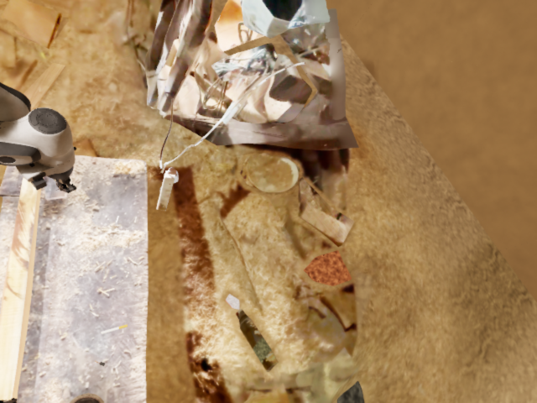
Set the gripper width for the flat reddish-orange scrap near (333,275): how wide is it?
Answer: Approximately 0.15 m.
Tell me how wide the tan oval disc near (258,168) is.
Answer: Approximately 0.25 m.
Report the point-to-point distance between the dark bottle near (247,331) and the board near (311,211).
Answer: Approximately 0.54 m.
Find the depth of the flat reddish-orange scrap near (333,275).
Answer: Approximately 1.34 m.
